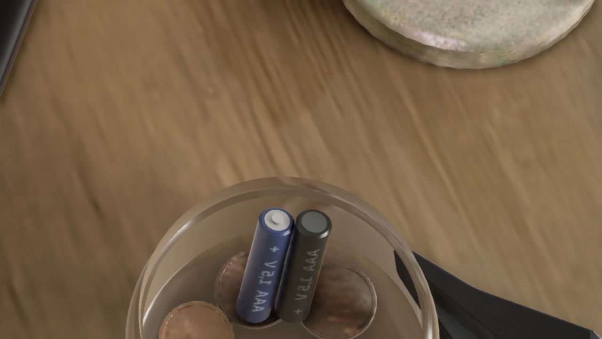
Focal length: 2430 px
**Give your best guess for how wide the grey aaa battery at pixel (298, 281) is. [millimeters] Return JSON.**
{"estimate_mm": 10}

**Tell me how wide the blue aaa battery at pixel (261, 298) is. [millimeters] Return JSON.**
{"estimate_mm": 10}

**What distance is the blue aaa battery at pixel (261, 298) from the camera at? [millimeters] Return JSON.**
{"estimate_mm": 695}

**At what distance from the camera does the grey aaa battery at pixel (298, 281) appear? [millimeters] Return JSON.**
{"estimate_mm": 687}

